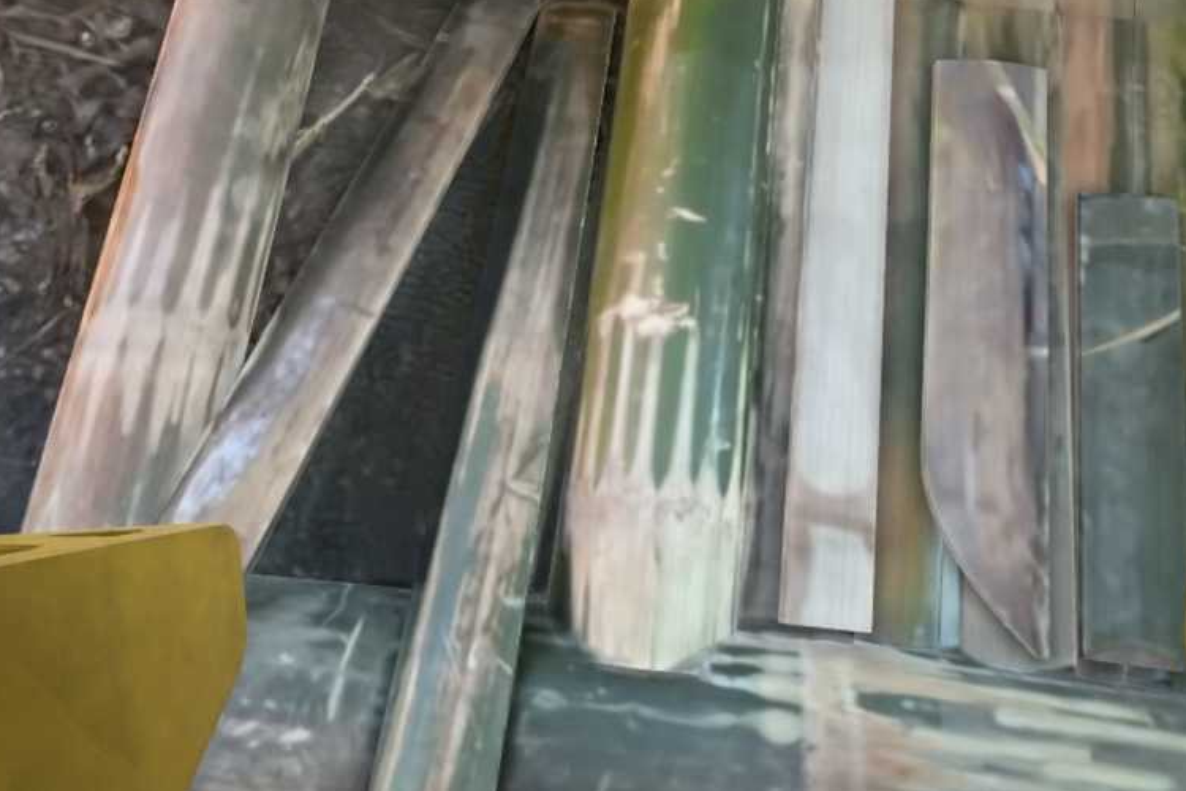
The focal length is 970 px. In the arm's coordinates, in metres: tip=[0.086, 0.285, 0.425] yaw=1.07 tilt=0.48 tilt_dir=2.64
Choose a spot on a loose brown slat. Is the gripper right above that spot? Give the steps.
Loose brown slat: pixel (313, 358)
Where the gripper would land: (656, 558)
Offset right in the image ≈ -0.164 m
Offset up in the image ≈ 0.091 m
Image right, in the arm's axes = (cos(yaw), sin(yaw)) = (cos(1.07), sin(1.07)) = (0.480, 0.877)
Image up, in the arm's axes = (-sin(yaw), cos(yaw)) = (-0.877, 0.480)
Move = offset right × image right + offset up × image up = -0.164 × (0.480, 0.877) + 0.091 × (-0.877, 0.480) = (-0.159, -0.100) m
New position = tip + move = (0.086, 0.285) + (-0.159, -0.100) = (-0.073, 0.185) m
Distance to move = √((-0.159)² + (-0.100)²) = 0.188 m
Lined up (within 0.02 m)? 0.188 ≥ 0.02, so no
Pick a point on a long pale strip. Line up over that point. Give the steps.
Long pale strip: pixel (818, 459)
Where the gripper would land: (656, 558)
Offset right in the image ≈ 0.073 m
Offset up in the image ≈ 0.042 m
Image right, in the arm's axes = (cos(yaw), sin(yaw)) = (cos(1.07), sin(1.07)) = (0.480, 0.877)
Image up, in the arm's axes = (-sin(yaw), cos(yaw)) = (-0.877, 0.480)
Move = offset right × image right + offset up × image up = 0.073 × (0.480, 0.877) + 0.042 × (-0.877, 0.480) = (-0.002, 0.084) m
New position = tip + move = (0.086, 0.285) + (-0.002, 0.084) = (0.084, 0.369) m
Distance to move = √((-0.002)² + 0.084²) = 0.084 m
Lined up before the move (within 0.02 m)? 0.084 ≥ 0.02, so no
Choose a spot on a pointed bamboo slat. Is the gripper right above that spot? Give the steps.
Pointed bamboo slat: pixel (993, 415)
Where the gripper would land: (656, 558)
Offset right in the image ≈ 0.154 m
Offset up in the image ≈ 0.063 m
Image right, in the arm's axes = (cos(yaw), sin(yaw)) = (cos(1.07), sin(1.07)) = (0.480, 0.877)
Image up, in the arm's axes = (-sin(yaw), cos(yaw)) = (-0.877, 0.480)
Move = offset right × image right + offset up × image up = 0.154 × (0.480, 0.877) + 0.063 × (-0.877, 0.480) = (0.019, 0.165) m
New position = tip + move = (0.086, 0.285) + (0.019, 0.165) = (0.105, 0.450) m
Distance to move = √(0.019² + 0.165²) = 0.166 m
Lined up (within 0.02 m)? 0.166 ≥ 0.02, so no
